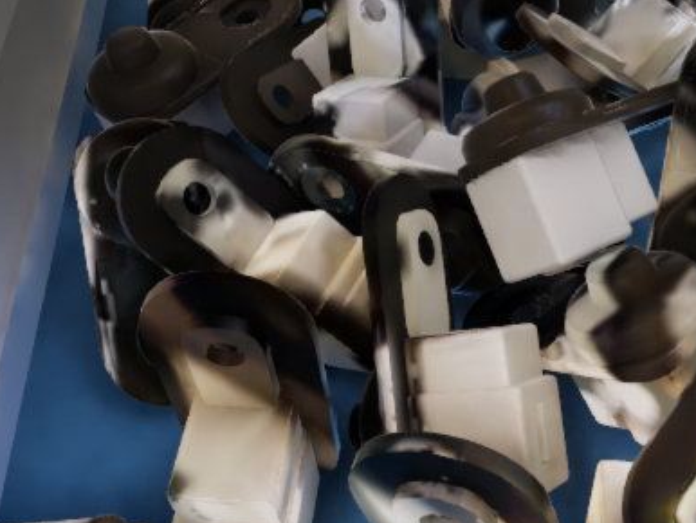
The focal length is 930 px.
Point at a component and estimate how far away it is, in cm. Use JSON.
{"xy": [538, 220], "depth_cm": 14.9}
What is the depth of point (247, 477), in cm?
13.3
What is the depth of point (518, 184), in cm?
15.0
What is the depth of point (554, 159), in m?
0.15
